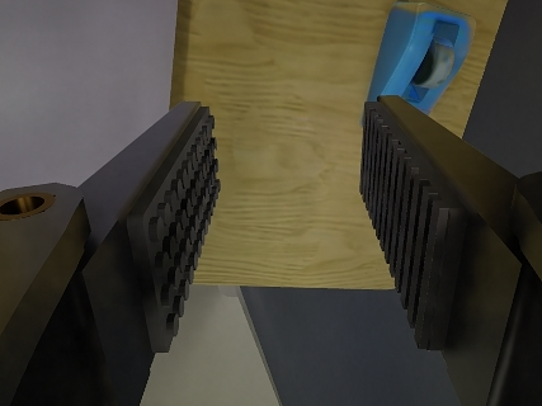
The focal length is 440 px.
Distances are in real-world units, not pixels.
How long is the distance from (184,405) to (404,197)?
5.148 ft

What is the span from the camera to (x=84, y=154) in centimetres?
21.1

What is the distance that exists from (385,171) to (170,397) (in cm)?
152.4

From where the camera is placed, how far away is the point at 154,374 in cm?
136.9

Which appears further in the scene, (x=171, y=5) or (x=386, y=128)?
(x=171, y=5)

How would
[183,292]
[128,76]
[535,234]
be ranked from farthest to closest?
1. [128,76]
2. [183,292]
3. [535,234]

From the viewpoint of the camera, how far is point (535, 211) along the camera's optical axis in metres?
0.038

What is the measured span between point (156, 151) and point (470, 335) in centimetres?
5.1

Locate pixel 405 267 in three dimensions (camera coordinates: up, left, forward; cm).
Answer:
(-1.0, -2.0, 6.7)

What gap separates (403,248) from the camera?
6.8 centimetres

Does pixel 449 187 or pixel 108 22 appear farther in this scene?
pixel 108 22

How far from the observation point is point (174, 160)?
2.70 inches

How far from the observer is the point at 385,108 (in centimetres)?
9.1

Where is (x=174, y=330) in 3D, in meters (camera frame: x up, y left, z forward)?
(-0.018, 0.013, 0.061)

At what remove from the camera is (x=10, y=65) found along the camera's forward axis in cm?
15.9

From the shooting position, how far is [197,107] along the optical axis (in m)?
0.097

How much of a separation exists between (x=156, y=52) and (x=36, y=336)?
9.51 inches

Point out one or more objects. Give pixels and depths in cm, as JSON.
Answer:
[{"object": "tape roll", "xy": [433, 70], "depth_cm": 33.3}]
